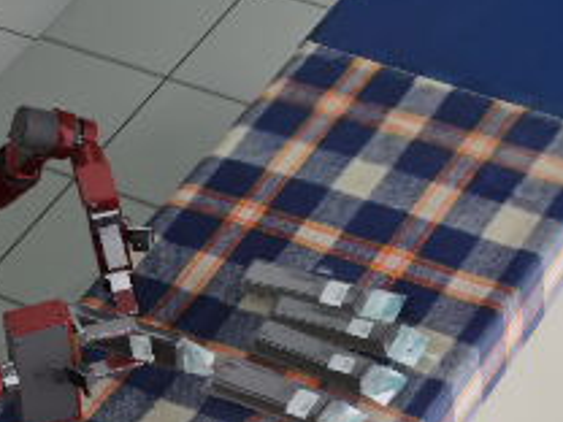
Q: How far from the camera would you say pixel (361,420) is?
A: about 2.90 meters
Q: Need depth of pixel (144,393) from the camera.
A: about 3.00 meters
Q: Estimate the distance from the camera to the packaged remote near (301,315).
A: about 3.03 meters
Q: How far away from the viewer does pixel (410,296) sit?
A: about 3.07 meters
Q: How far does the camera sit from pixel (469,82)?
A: about 3.37 meters
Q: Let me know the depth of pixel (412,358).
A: about 2.97 meters
